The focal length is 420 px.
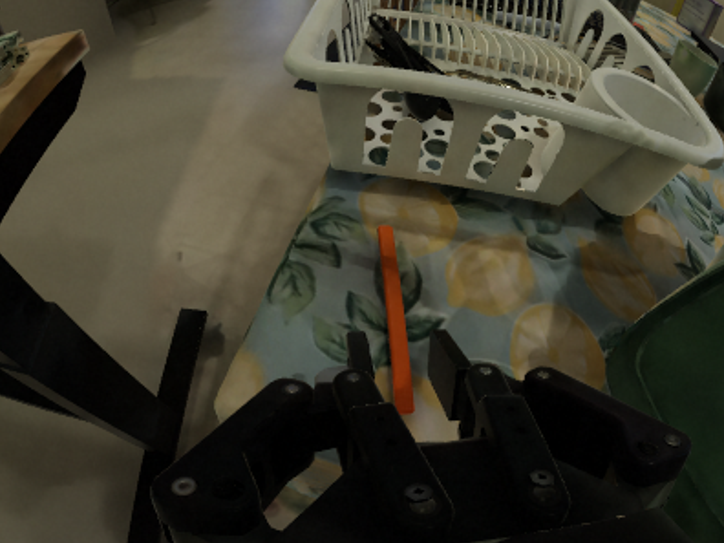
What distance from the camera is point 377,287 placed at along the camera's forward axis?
0.283m

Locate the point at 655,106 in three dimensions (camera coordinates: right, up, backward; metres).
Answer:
(0.266, 0.149, -0.300)

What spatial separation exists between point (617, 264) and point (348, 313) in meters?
0.228

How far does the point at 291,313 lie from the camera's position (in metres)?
0.268

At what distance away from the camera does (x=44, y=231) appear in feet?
3.950

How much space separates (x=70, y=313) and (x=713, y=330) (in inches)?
53.67

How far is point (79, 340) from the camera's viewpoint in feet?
1.556

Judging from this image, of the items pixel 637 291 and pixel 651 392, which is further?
pixel 637 291

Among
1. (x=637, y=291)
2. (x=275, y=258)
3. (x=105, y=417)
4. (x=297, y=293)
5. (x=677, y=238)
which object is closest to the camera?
(x=297, y=293)

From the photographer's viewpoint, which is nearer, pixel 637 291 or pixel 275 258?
pixel 637 291

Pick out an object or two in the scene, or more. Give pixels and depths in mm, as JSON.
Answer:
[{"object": "orange strip", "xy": [404, 403], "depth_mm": 230}, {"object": "white plastic container", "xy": [620, 170], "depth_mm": 287}]

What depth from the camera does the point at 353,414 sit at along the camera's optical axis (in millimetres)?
98

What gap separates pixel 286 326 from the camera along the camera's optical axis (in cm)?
26.2

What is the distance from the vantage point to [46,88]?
1.104 ft

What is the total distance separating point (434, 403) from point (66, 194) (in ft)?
5.283

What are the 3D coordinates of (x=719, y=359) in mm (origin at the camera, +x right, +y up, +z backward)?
(194, -43, -168)

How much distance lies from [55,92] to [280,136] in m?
1.184

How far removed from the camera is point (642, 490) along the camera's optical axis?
79mm
